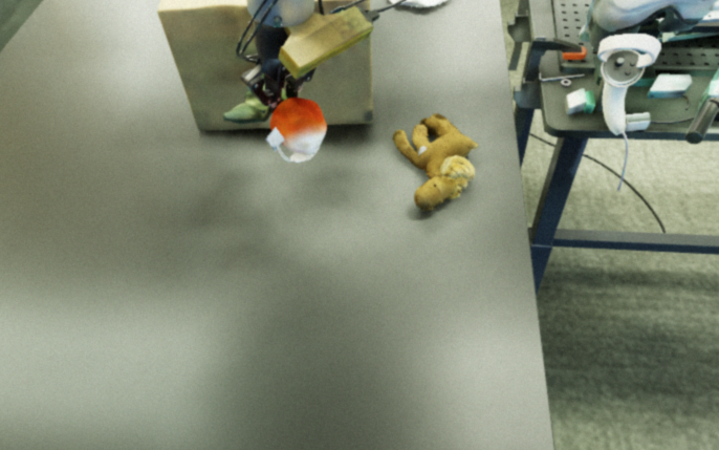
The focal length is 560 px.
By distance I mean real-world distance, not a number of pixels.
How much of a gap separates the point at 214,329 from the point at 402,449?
0.324m

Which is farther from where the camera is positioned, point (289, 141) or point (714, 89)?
point (714, 89)

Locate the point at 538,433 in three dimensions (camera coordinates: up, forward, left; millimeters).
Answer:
(-264, 724, -225)

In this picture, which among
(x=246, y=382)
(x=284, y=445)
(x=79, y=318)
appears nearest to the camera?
(x=284, y=445)

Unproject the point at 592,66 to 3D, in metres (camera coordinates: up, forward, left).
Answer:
(0.296, 1.090, -0.434)

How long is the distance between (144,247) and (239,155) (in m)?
0.258

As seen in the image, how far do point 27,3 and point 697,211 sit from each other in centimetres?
217.3

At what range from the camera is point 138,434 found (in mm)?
732

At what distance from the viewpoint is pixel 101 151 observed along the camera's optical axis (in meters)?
1.098

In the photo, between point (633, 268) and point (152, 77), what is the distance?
146.8cm

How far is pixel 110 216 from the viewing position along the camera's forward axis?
0.985 metres

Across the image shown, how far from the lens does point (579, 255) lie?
5.889 ft

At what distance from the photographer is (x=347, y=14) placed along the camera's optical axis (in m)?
0.731

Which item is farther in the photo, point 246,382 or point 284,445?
point 246,382

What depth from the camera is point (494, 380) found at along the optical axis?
2.530 feet

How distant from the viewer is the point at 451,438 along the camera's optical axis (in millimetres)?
722

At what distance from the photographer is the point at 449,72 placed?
3.980 ft

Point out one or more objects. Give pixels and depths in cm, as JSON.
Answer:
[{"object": "brown moose", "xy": [442, 166], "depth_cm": 94.6}, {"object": "vr controller", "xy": [629, 61], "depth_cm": 93.9}]
